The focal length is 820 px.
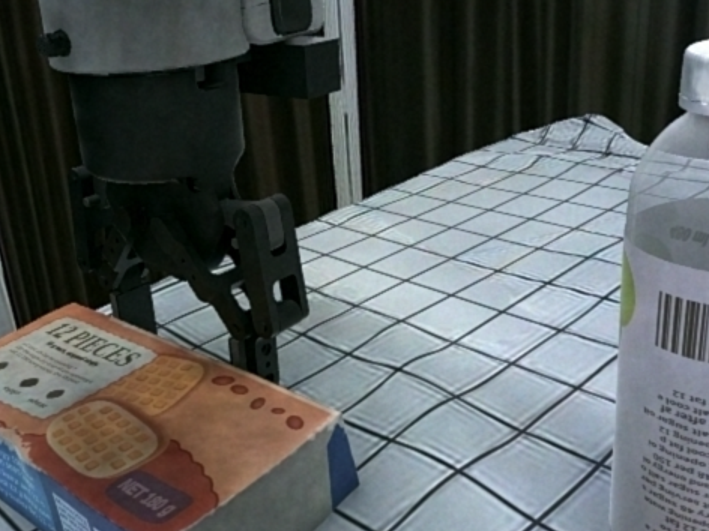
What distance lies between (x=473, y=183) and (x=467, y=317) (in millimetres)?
261

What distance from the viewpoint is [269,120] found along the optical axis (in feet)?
2.877

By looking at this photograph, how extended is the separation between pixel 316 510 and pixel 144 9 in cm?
20.9

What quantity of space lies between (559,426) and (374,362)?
107 mm

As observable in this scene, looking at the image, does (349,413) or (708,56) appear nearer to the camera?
(708,56)

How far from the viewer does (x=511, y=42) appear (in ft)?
3.364

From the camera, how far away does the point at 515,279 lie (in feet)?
1.764

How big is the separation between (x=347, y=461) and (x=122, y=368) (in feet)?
0.387

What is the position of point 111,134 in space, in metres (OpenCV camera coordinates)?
(-0.102, -0.055, 0.339)

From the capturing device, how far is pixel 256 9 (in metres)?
0.354

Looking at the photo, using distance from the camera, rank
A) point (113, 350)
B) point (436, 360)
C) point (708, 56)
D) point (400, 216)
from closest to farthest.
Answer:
1. point (708, 56)
2. point (113, 350)
3. point (436, 360)
4. point (400, 216)

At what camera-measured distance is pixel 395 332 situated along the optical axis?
480mm

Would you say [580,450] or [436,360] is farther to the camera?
[436,360]

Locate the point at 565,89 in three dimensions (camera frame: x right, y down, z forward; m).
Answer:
(0.269, -0.226, 1.058)

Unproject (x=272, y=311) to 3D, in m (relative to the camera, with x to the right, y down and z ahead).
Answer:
(-0.035, 0.020, 0.351)

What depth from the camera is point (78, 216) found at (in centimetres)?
42.2

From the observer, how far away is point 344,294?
1.753ft

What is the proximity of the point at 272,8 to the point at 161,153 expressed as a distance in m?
0.086

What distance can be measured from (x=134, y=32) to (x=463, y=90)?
76.7cm

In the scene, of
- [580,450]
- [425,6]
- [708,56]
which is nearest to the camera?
[708,56]

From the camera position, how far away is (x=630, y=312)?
0.259 metres

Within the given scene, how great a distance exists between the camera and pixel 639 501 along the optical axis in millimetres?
275

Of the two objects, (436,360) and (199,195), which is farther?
(436,360)
